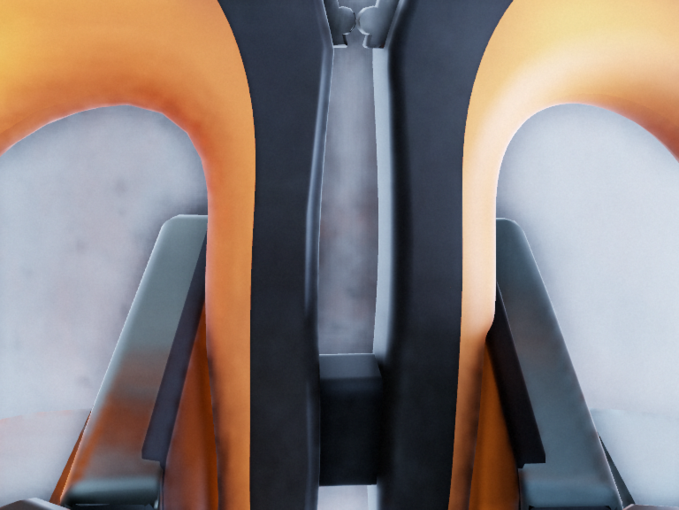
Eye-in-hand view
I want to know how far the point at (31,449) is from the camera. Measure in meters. 0.055m
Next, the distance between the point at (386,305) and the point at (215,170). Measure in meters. 0.018m
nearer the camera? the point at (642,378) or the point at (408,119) The point at (408,119)
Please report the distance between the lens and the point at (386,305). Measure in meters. 0.062m
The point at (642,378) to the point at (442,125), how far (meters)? 0.053m
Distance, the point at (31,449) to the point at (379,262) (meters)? 0.032m
